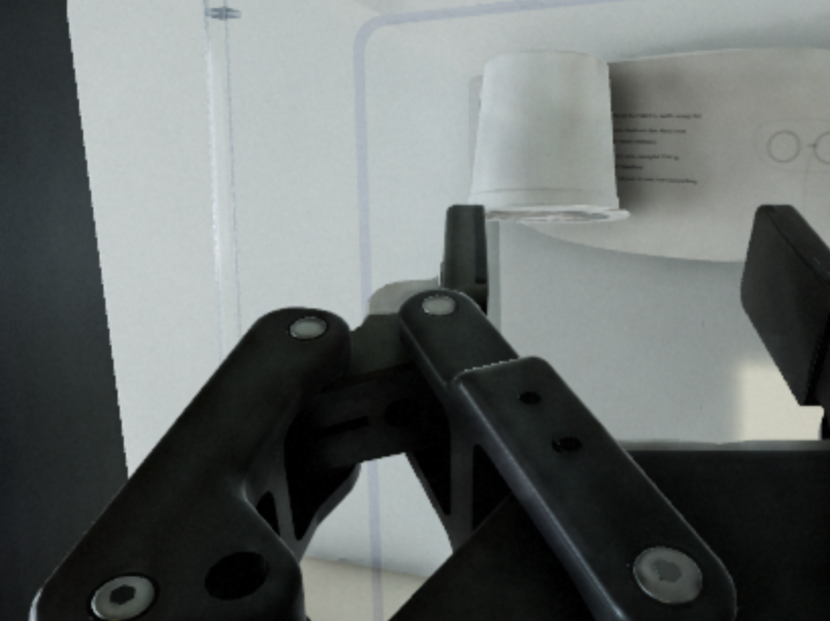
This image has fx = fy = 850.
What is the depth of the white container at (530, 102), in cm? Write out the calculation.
Real size ≈ 5.0 cm
Opposite edges: (548, 48), (548, 222)
Size in the image = 222 - 48 = 174 px
Distance from the camera = focal length * real size / size in the image = 850 * 5.0 / 174 = 24.4 cm
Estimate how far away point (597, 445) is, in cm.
8.8
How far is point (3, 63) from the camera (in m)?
0.711
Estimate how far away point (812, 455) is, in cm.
9.8
